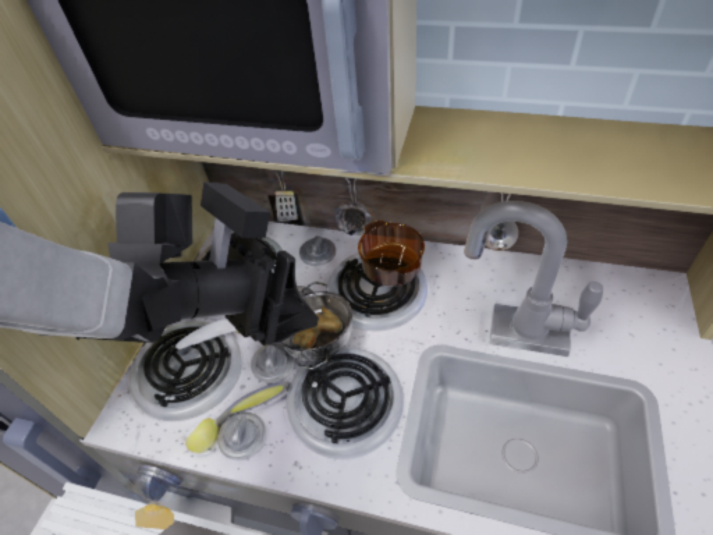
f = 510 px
Question: How much distance separates the camera from the stove knob at [244, 435], in centimeters?
Answer: 55.7 centimetres.

Question: distance from camera to the silver metal pot at [332, 344], in centimeters?
Answer: 59.6 centimetres.

Question: Which sits in front relative to the camera, the tap lever at [589, 296] or the clear brown orange pot at [390, 243]?
Answer: The tap lever.

Question: How far does the panel knob at [153, 484] lie from the point of view of this shot, in centimeters?
Answer: 58.8 centimetres.

Question: Guess how far the tap spout at [483, 218] is from the lens. [centimeters]
Answer: 51.4 centimetres.

